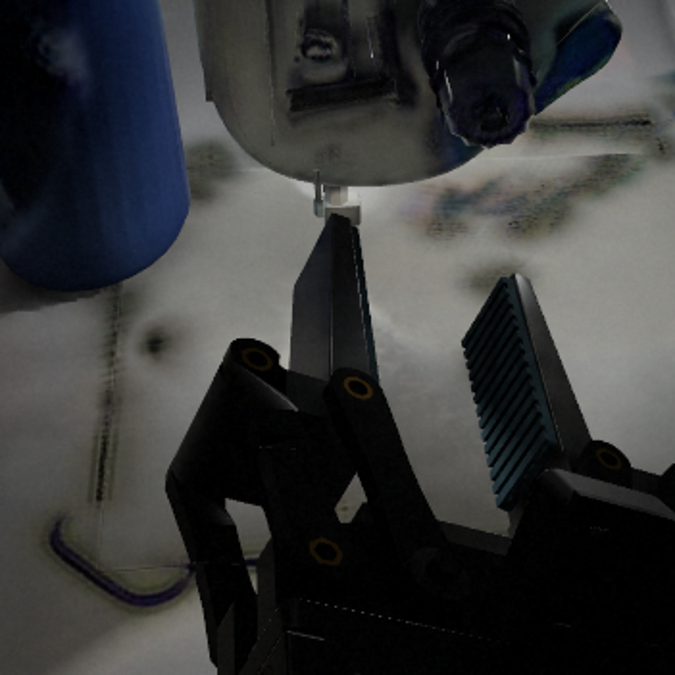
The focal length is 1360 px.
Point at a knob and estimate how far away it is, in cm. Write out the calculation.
Pixel: (500, 83)
Opposite edges: (472, 40), (499, 143)
Size in pixels = sqrt((499 - 472)**2 + (143 - 40)**2) = 106 px
Actual size ~ 2.4 cm
Distance from the camera = focal length * actual size / size in pixels = 1360 * 2.4 / 106 = 30.8 cm
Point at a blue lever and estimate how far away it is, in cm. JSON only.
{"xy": [579, 56], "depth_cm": 33.7}
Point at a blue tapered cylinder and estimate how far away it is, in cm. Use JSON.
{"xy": [60, 110], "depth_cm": 39.2}
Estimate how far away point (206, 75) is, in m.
0.351
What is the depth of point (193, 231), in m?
0.463
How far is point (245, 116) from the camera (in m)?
0.350
